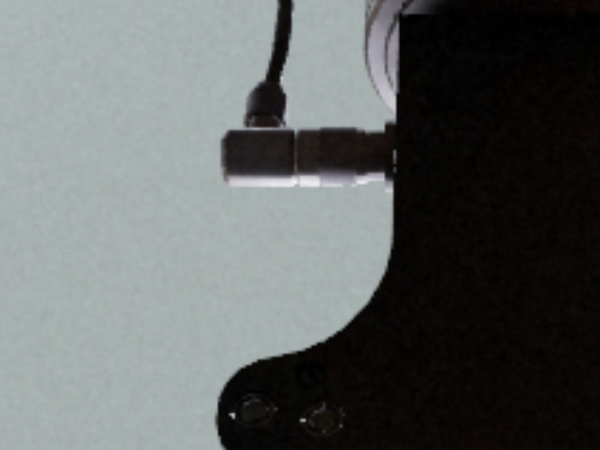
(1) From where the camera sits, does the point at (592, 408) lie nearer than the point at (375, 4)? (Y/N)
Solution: Y
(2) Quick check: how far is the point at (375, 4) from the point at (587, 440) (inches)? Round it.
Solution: 4 inches
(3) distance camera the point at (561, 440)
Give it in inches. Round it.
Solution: 9 inches
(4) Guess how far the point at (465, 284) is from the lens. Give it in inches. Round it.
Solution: 10 inches
